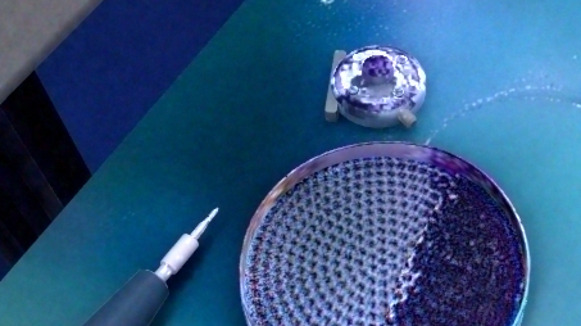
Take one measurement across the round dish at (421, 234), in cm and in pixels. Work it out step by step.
Real size ≈ 12.9 cm
Edge pixels: (240, 281), (529, 281)
Size in the image = 529 - 240 = 289 px
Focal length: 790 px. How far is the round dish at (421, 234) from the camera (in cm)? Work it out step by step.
Depth = focal length × real size / size in the image = 790 × 12.9 / 289 = 35.3 cm
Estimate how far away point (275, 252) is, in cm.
36.5
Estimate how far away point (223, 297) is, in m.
0.367
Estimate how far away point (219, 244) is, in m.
0.384
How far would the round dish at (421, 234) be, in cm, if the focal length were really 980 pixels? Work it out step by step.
Depth = focal length × real size / size in the image = 980 × 12.9 / 289 = 43.7 cm
